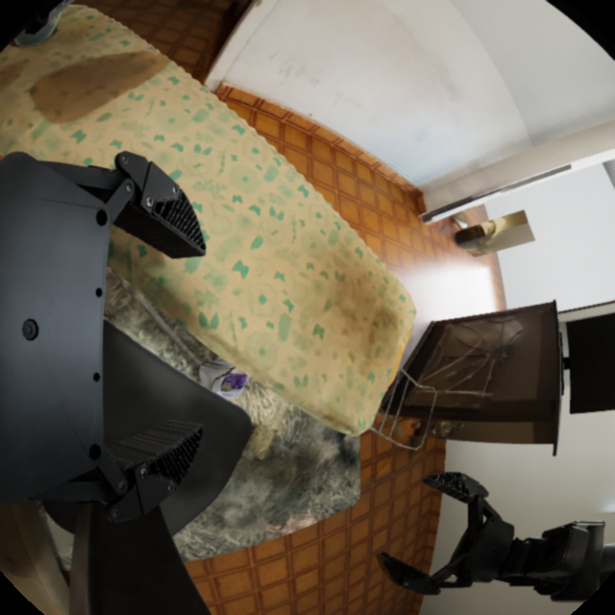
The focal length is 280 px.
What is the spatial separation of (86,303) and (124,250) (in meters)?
0.19

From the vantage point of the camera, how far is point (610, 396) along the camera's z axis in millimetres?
651

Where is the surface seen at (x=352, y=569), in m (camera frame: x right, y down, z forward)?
(0.283, 1.656, 1.195)

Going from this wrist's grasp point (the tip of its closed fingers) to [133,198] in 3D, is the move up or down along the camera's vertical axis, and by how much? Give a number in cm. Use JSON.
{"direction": "up", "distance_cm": 7.0}

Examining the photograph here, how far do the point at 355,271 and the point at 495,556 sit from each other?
0.42 meters

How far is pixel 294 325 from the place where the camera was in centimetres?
30.9

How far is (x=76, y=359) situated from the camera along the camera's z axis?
0.182 ft

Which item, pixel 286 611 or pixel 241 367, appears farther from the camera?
pixel 286 611

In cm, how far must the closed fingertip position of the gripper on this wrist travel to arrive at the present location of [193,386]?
56.6

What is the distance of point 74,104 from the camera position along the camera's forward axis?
172 millimetres

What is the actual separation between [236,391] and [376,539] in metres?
1.47

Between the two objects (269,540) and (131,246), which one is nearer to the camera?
(131,246)

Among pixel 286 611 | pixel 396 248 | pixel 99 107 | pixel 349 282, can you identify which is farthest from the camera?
pixel 396 248

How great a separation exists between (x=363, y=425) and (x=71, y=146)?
482 millimetres

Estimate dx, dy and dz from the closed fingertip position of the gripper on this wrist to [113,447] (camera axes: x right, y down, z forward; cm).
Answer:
(-1.8, 4.4, -8.6)

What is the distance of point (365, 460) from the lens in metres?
1.40

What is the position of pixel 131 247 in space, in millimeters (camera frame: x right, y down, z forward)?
(-159, -54, 213)

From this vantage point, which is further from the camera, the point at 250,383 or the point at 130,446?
the point at 250,383

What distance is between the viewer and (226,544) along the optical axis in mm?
826

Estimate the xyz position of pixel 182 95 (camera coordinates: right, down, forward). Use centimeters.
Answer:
(-16.0, -27.0, 25.8)

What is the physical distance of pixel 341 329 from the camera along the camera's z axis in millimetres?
352

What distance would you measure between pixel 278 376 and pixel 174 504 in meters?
0.62

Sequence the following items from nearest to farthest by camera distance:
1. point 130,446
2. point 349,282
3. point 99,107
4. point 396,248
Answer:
1. point 130,446
2. point 99,107
3. point 349,282
4. point 396,248

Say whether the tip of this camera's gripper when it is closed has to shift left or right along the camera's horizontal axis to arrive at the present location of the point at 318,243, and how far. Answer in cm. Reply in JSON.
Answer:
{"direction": "right", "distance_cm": 8.9}

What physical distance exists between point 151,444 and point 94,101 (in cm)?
35.1

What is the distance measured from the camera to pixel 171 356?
2.914 feet

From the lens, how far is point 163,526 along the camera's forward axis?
0.33 m
